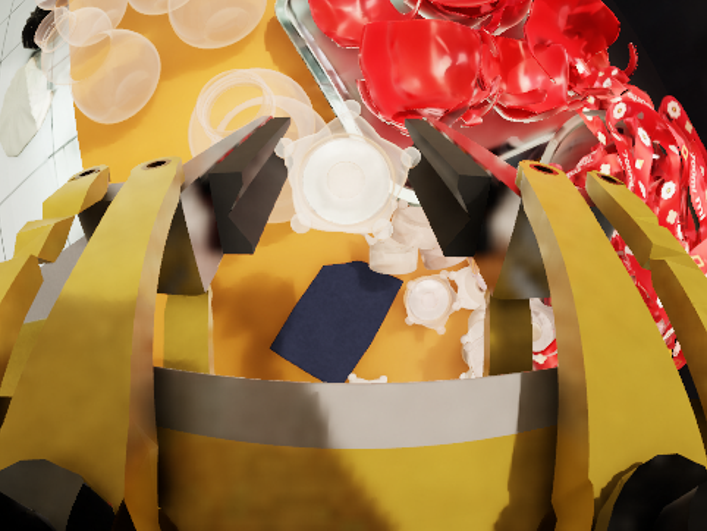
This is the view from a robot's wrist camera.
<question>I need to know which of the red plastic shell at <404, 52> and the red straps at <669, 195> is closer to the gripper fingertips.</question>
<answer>the red plastic shell</answer>
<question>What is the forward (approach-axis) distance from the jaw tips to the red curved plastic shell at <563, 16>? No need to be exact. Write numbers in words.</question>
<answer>seven inches</answer>
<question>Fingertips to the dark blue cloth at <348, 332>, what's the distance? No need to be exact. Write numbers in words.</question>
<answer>seven inches</answer>
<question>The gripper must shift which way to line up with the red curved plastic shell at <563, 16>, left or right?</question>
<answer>right</answer>
